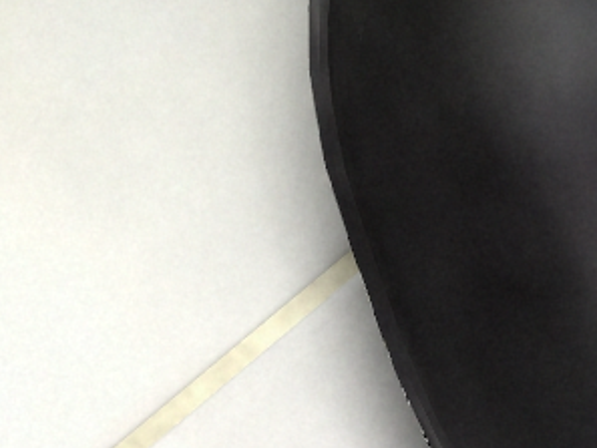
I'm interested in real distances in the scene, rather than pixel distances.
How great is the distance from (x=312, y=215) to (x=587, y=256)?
36mm

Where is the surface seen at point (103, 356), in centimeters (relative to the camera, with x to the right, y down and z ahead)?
(-2.3, 1.6, 36.9)

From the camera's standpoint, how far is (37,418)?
366 millimetres

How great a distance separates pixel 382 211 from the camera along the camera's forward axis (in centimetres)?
35.2

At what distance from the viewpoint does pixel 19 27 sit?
0.397 metres

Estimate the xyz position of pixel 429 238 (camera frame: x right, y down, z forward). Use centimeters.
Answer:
(1.5, 0.2, 35.3)

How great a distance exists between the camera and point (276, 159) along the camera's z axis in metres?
0.382

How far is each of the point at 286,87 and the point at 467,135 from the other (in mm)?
35

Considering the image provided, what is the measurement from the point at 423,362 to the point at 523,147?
3.5 cm

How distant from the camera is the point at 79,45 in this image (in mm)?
395

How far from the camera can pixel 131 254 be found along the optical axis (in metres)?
0.377

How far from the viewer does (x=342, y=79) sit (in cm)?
35.6

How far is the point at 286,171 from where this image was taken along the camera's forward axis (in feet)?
1.251

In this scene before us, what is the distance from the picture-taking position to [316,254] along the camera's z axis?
37.4cm

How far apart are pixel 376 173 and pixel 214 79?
43 mm

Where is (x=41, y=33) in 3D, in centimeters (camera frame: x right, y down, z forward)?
(-3.3, -2.4, 39.6)
